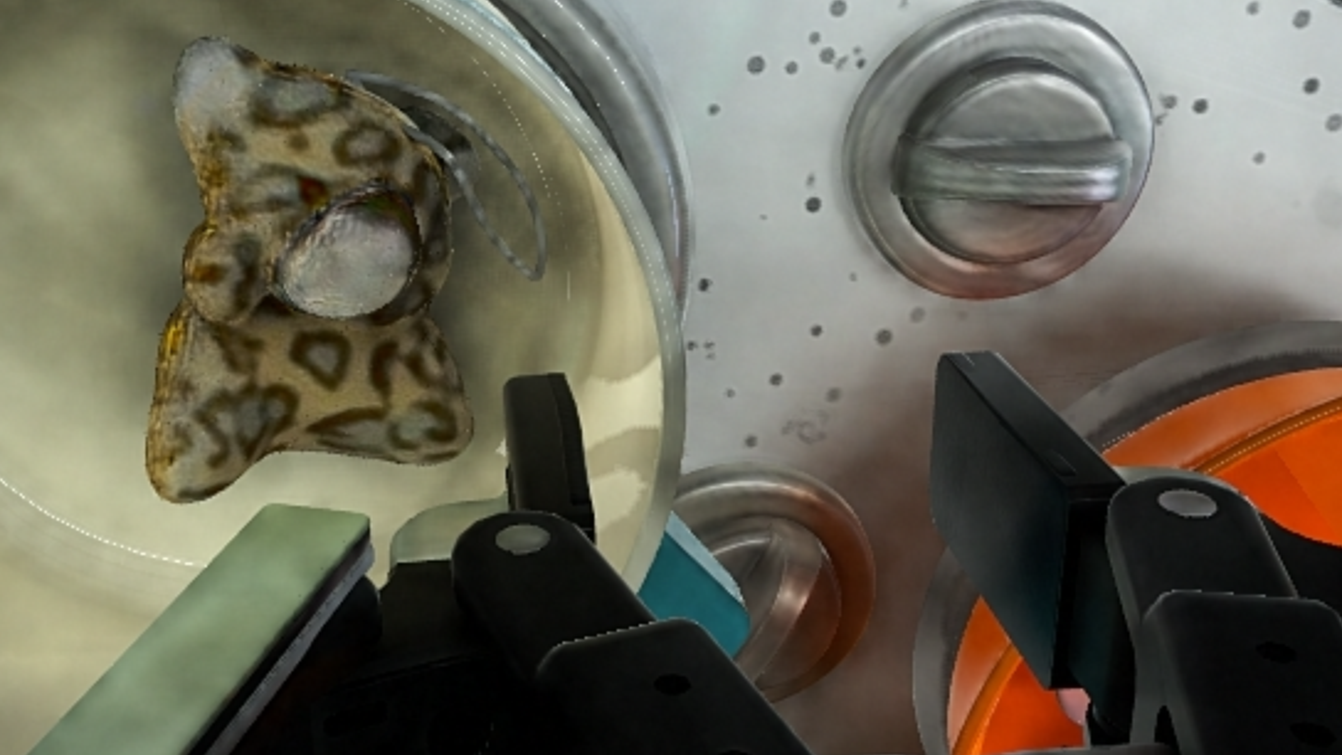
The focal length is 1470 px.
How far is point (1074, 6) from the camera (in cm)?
24.9
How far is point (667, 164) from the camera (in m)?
0.242
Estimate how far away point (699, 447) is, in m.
0.274
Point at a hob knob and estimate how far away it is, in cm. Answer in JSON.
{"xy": [1034, 144], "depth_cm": 24.5}
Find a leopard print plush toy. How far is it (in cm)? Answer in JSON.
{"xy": [366, 358], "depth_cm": 21.7}
